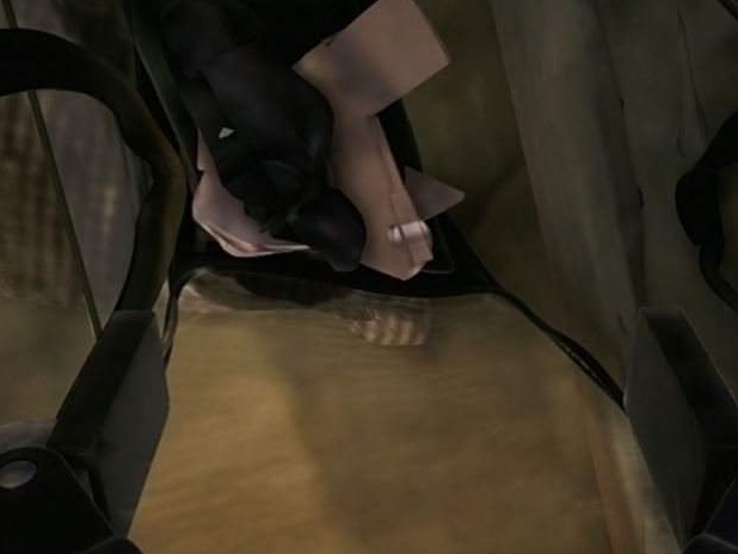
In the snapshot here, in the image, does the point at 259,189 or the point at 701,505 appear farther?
the point at 259,189

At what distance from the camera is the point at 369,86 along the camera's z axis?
26.84 inches

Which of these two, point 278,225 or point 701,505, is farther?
point 278,225

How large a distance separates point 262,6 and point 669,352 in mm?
696

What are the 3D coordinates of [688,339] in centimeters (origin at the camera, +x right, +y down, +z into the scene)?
(5.0, 1.0, 13.3)

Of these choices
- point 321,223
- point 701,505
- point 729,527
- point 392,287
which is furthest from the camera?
point 392,287

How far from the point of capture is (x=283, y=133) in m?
0.68

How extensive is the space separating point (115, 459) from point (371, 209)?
1.933ft

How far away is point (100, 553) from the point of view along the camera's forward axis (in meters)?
0.09

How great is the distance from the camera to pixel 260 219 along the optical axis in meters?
0.74

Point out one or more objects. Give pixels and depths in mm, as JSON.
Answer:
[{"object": "pink clothing", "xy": [364, 167], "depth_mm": 706}]

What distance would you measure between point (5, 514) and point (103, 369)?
0.03m

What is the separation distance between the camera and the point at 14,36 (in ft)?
0.97

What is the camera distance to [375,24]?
65.3 centimetres

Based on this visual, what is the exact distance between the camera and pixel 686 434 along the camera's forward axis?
12.1 cm

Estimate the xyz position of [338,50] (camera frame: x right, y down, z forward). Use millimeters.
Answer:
(-24, -182, 684)

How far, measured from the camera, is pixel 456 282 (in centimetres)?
93.4

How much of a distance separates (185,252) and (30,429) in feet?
2.73
